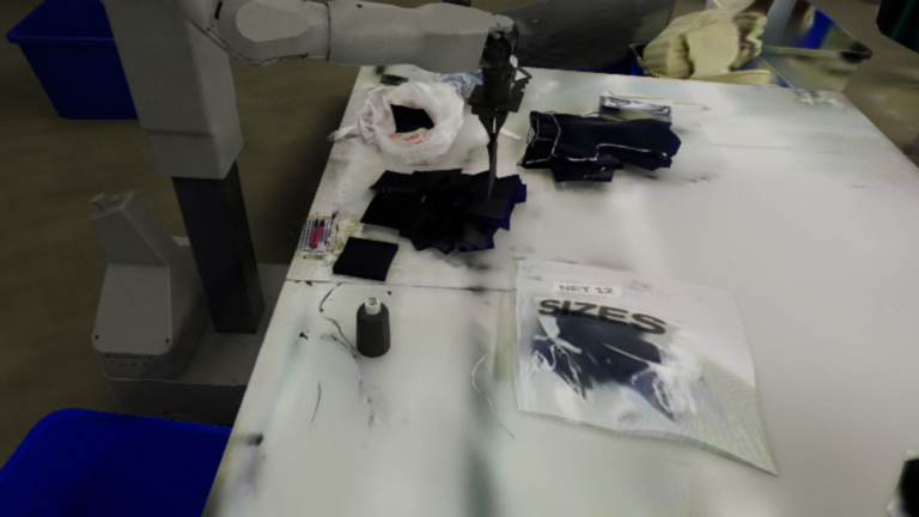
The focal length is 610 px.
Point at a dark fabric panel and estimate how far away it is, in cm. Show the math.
Position in the image: (580, 131)
Opposite edges: (557, 135), (678, 137)
Size in pixels = sqrt((678 - 557)^2 + (137 - 135)^2) = 121 px
True size: about 33.3 cm
Depth = focal length * true size / size in pixels = 610 * 33.3 / 121 = 167.9 cm
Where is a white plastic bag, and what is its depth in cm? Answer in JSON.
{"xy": [443, 115], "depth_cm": 170.8}
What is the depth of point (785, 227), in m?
1.486
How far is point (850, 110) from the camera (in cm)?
202.5
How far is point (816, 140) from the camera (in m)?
1.847
